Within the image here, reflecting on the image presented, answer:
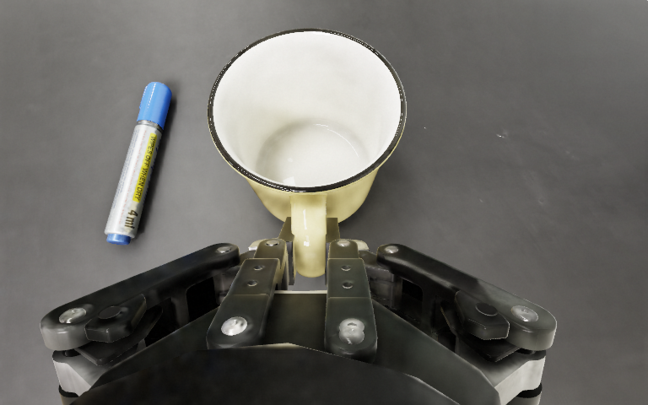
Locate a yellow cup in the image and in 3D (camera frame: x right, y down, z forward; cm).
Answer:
[289,140], at (-2.6, -4.7, 22.8)

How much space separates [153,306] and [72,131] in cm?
22.5

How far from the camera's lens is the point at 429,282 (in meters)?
0.10

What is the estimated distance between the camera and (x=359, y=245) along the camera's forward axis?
0.13m

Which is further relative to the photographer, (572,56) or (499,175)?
(572,56)

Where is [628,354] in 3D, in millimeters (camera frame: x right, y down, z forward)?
(192, 96, 190)

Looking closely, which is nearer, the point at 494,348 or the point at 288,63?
the point at 494,348

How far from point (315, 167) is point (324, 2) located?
0.585 feet

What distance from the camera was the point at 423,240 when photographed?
21.3 cm

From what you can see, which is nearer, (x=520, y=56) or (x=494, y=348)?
(x=494, y=348)

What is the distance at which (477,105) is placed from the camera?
251 mm

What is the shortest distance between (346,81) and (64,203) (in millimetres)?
218

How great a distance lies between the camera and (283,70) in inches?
7.05

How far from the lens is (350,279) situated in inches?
3.38

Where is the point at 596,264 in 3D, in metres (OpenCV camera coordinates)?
(0.188, 0.043, 0.209)

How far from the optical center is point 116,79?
256 millimetres

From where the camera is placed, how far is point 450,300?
0.297 feet

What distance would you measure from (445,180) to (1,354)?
12.38 inches
